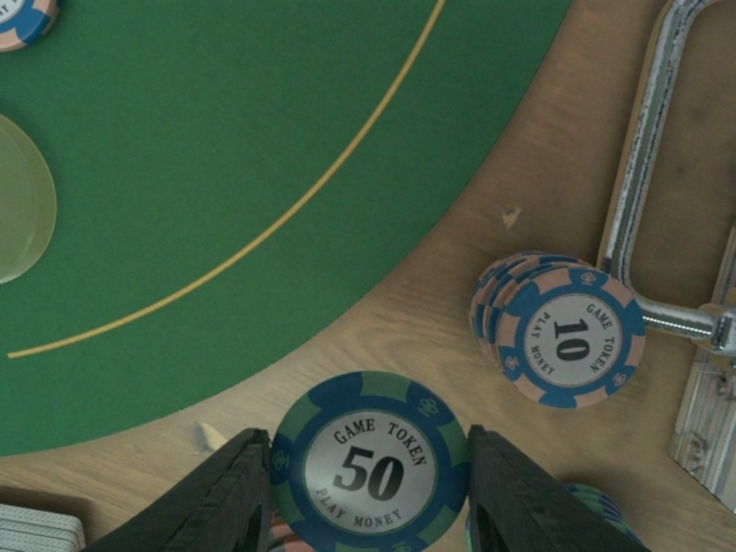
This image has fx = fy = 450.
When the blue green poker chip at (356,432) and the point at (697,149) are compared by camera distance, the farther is the point at (697,149).
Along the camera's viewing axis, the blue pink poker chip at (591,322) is 12.2 cm out.
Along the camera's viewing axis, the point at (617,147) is 14.5 cm out.
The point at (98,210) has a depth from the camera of 14.9 cm.
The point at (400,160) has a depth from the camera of 14.4 cm.
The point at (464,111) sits 14.1 cm from the camera.
